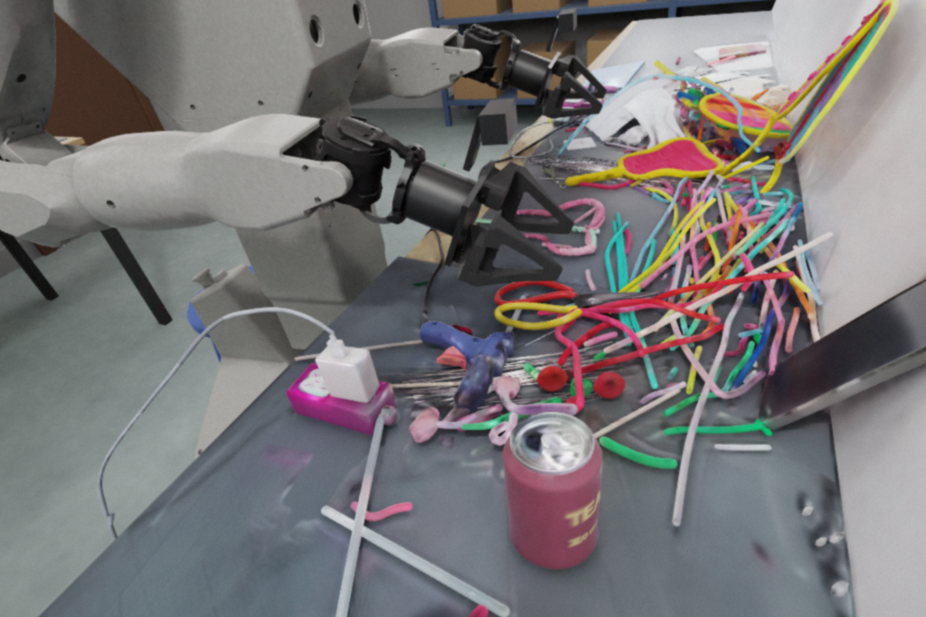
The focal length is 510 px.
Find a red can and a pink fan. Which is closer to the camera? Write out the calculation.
Red can: at (541, 462), depth ≈ 31.9 cm
Pink fan: at (681, 152), depth ≈ 90.2 cm
Compare the depths: 31.9 < 90.2
Closer to the camera: red can
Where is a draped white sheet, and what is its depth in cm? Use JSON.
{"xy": [651, 109], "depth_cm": 99.5}
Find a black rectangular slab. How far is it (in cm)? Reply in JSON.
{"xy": [899, 337], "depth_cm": 35.8}
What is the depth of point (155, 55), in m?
0.630
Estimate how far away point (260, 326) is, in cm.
100.5
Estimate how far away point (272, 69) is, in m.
0.603
